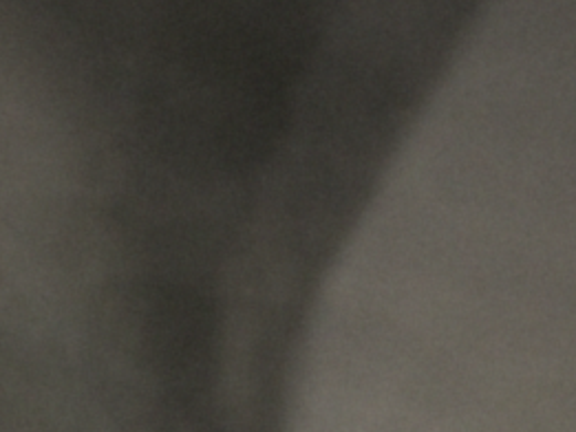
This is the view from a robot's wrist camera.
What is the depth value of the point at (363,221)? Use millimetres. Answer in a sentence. Along the camera's viewing axis, the point at (363,221) is 112 millimetres out.
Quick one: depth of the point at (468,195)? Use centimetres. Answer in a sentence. In this image, the depth of the point at (468,195) is roughly 11 centimetres.
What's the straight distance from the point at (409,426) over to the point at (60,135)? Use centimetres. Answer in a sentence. The segment joining the point at (409,426) and the point at (60,135) has a length of 4 centimetres.
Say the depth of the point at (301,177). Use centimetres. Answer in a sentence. Looking through the camera, the point at (301,177) is about 11 centimetres away.
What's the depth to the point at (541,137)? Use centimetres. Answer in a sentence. The point at (541,137) is at a depth of 10 centimetres.
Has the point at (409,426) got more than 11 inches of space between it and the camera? No.
